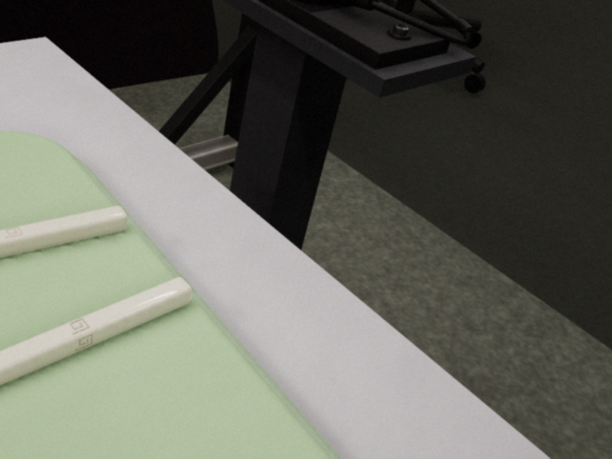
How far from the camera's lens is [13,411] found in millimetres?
193

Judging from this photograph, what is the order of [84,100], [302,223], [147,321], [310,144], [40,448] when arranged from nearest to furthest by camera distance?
[40,448], [147,321], [84,100], [310,144], [302,223]

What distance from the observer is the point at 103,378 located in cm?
20.9

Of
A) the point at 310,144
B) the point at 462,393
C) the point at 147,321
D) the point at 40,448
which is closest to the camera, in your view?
the point at 40,448

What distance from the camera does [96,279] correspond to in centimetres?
24.0

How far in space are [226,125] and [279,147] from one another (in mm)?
1004

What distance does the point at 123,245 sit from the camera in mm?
257

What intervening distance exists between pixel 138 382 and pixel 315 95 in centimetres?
37.2

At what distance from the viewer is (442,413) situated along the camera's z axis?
9.62 inches

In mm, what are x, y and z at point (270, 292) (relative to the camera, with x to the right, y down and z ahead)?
(-13, 24, 274)

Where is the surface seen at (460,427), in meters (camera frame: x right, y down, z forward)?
(0.051, 0.065, 0.241)

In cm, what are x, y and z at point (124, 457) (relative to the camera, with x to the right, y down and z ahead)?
(-4.8, 6.0, 19.0)

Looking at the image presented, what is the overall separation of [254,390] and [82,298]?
0.211 ft

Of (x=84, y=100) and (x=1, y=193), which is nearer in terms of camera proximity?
(x=1, y=193)

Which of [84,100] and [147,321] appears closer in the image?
[147,321]

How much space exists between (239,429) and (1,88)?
235 millimetres

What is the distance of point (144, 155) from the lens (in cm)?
33.1

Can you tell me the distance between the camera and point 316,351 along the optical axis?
25.5 cm

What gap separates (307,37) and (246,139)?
0.134 m

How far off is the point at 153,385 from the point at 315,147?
39.7 centimetres

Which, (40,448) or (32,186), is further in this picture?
(32,186)

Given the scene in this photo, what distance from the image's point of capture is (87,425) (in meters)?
0.195

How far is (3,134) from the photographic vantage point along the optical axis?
0.296 m
